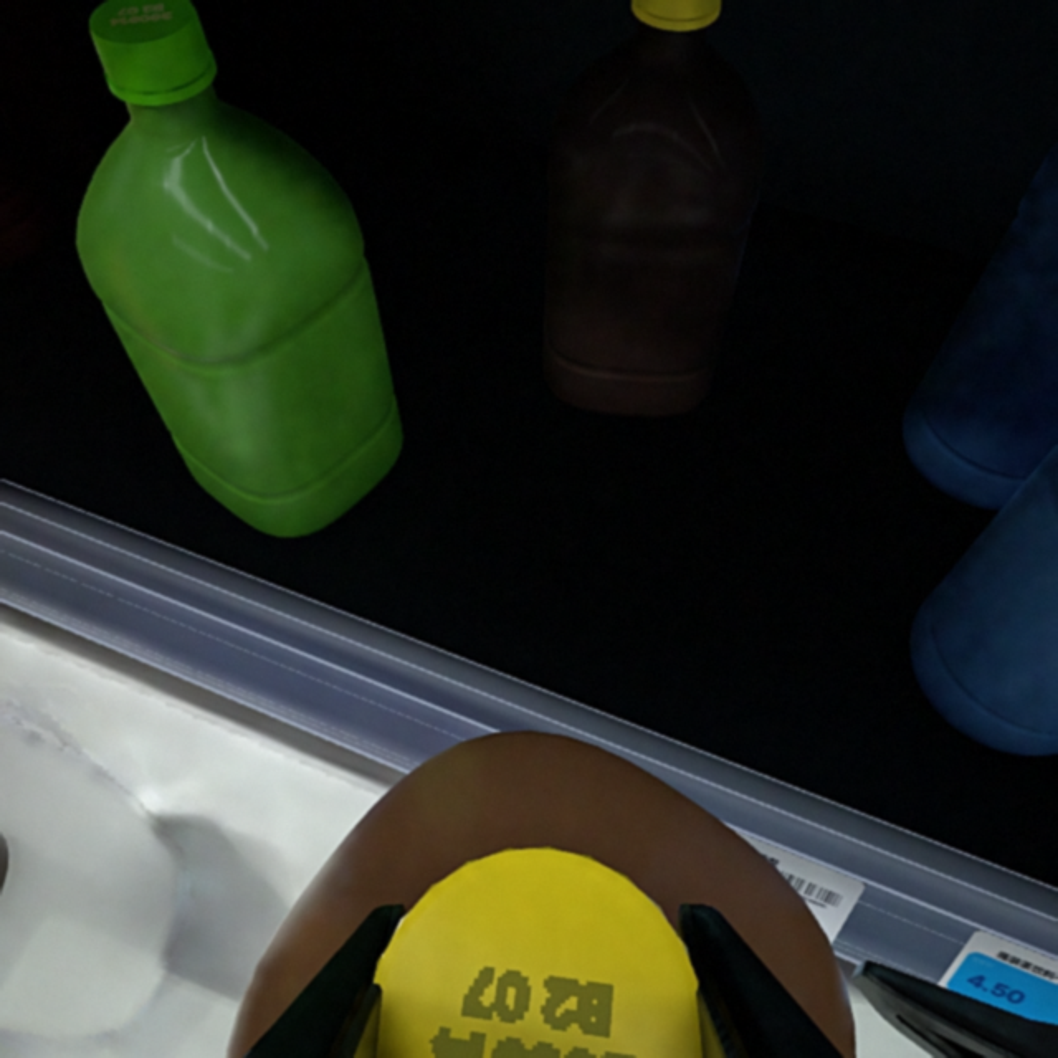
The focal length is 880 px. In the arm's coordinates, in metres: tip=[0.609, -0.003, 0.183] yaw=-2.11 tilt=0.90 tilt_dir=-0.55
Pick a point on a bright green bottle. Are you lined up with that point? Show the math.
Bright green bottle: pixel (205, 194)
Going straight down, the gripper lands at: (530, 1038)
Error right in the picture ≈ -0.102 m
Error up in the picture ≈ 0.228 m
Picture right, in the arm's axes = (cos(yaw), sin(yaw)) = (cos(-2.11), sin(-2.11)) = (-0.513, -0.858)
Picture up, in the arm's axes = (-sin(yaw), cos(yaw)) = (0.858, -0.513)
Move = error right × picture right + error up × picture up = -0.102 × (-0.513, -0.858) + 0.228 × (0.858, -0.513) = (0.248, -0.029) m
Target = tip + move = (0.609, -0.003) + (0.248, -0.029) = (0.857, -0.032) m
Distance to move = √(0.248² + (-0.029)²) = 0.250 m
Lined up (within 0.02 m)? 0.250 ≥ 0.02, so no
